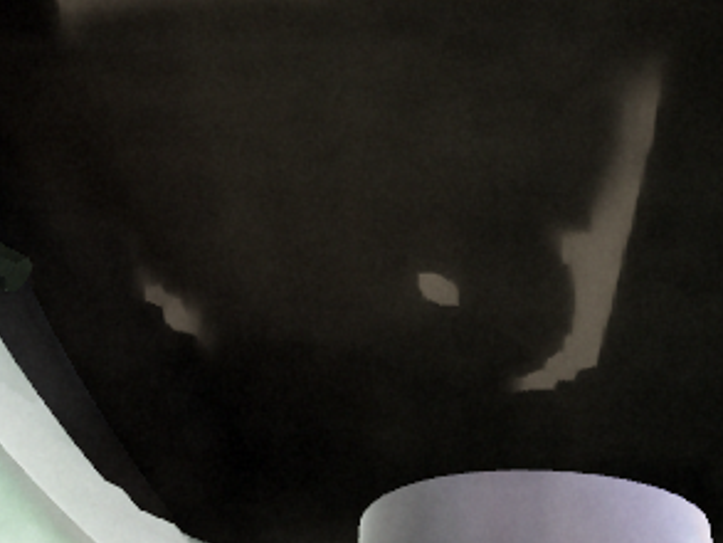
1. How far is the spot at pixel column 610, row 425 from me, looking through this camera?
The camera is 27.6 cm from the spot at pixel column 610, row 425.
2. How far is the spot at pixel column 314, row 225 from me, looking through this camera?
The camera is 22.9 cm from the spot at pixel column 314, row 225.
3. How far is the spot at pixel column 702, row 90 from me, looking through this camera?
The camera is 16.1 cm from the spot at pixel column 702, row 90.
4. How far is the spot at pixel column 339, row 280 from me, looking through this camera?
The camera is 24.5 cm from the spot at pixel column 339, row 280.
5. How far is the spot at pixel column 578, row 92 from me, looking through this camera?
The camera is 17.2 cm from the spot at pixel column 578, row 92.
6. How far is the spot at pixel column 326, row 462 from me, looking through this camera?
The camera is 34.4 cm from the spot at pixel column 326, row 462.
